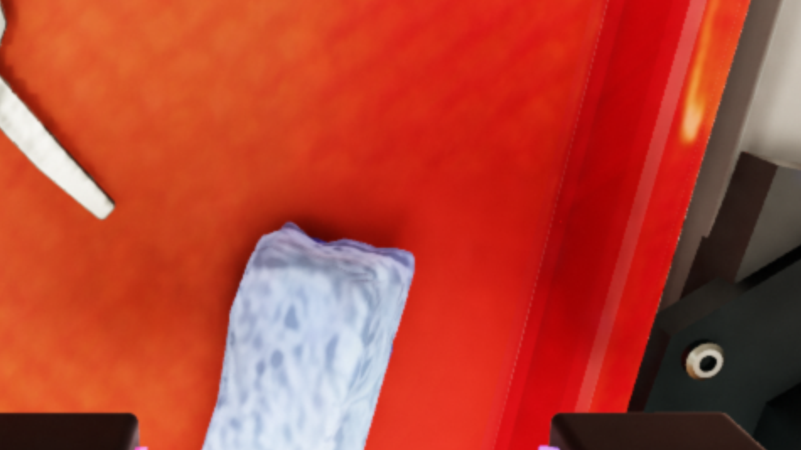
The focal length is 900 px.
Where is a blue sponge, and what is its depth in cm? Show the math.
Location: (274, 405)
Edge pixels: (219, 388), (368, 429)
Apparent span = sqrt((368 - 219)^2 + (429 - 388)^2) = 155 px
True span ≈ 3.0 cm
Distance = focal length * true span / apparent span = 900 * 3.0 / 155 = 17.4 cm
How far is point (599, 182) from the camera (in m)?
0.17
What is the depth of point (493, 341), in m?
0.19
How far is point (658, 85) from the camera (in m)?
0.16
